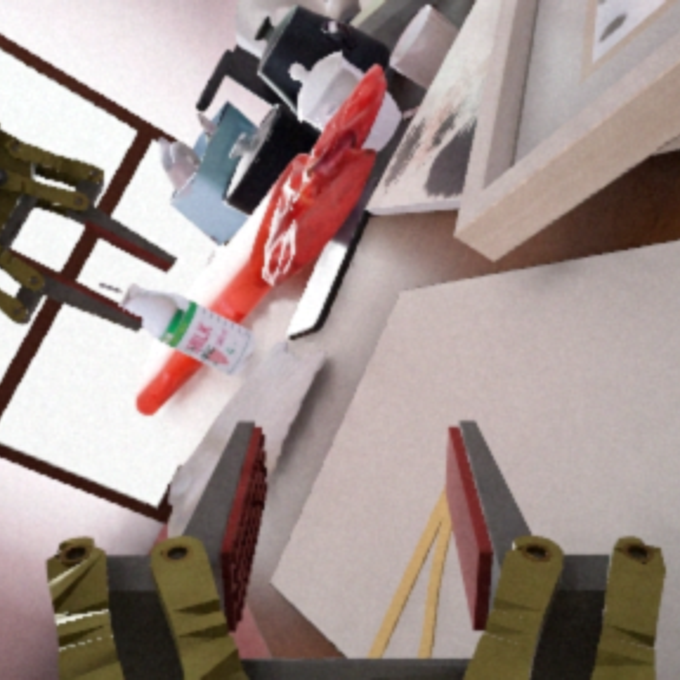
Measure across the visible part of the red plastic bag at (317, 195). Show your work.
Actual size ≈ 24.0 cm
Endpoints: (273, 285), (382, 67)
Size in pixels = √((382 − 273)² + (285 − 67)²) = 244 px
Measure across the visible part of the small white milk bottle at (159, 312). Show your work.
Actual size ≈ 16.5 cm
Endpoints: (100, 283), (250, 358)
Size in pixels = √((250 − 100)² + (358 − 283)²) = 168 px
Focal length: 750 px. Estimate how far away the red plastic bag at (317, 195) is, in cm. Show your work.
Depth = focal length × actual size ÷ size in pixels = 750 × 24.0 ÷ 244 = 73.8 cm
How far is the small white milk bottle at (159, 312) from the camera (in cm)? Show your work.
Depth = focal length × actual size ÷ size in pixels = 750 × 16.5 ÷ 168 = 73.7 cm
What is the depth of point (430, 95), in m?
0.622
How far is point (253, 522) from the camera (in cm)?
18.6
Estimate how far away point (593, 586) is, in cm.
14.3
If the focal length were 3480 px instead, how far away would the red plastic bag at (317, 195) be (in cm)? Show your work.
Depth = focal length × actual size ÷ size in pixels = 3480 × 24.0 ÷ 244 = 342.3 cm
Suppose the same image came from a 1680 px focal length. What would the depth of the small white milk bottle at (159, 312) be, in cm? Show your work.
Depth = focal length × actual size ÷ size in pixels = 1680 × 16.5 ÷ 168 = 165.0 cm
